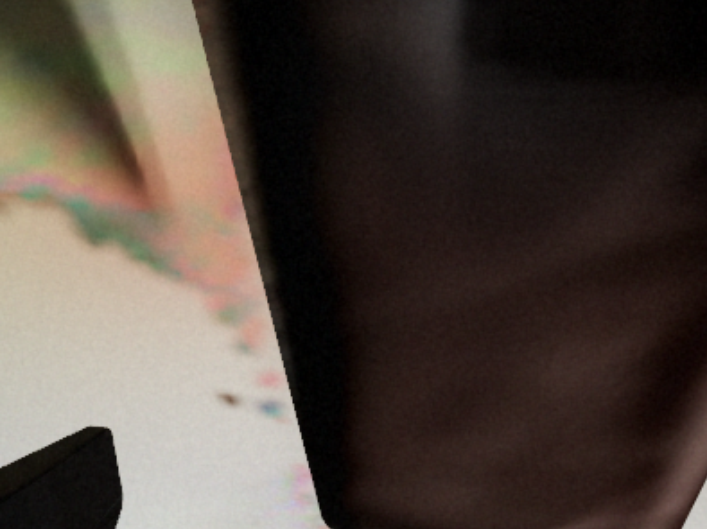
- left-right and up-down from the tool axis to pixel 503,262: 8 mm right, 28 mm up
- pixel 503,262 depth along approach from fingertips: 14 mm
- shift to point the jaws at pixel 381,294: 9 mm left, 21 mm up
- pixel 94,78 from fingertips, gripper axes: 48 mm left, 50 mm up, 23 mm forward
